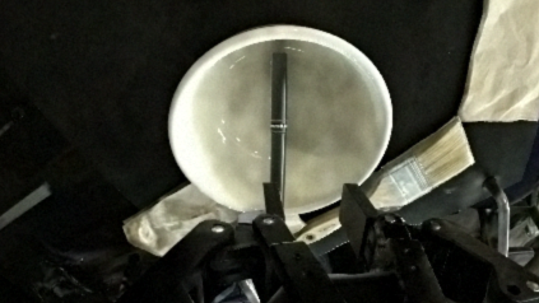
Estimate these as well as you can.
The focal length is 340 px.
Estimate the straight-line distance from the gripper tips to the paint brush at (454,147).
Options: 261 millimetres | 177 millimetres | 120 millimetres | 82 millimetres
177 millimetres
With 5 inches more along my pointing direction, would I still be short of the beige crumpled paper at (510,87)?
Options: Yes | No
No
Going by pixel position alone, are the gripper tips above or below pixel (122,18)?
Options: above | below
below
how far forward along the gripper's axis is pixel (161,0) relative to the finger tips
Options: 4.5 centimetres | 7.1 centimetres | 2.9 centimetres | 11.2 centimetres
7.1 centimetres
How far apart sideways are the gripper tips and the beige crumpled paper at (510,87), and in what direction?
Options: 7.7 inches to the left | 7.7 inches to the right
7.7 inches to the right
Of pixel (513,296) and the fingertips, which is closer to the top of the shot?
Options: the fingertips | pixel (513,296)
the fingertips
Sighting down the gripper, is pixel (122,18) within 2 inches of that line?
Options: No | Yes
No
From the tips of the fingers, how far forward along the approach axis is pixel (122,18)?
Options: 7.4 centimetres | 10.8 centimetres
7.4 centimetres
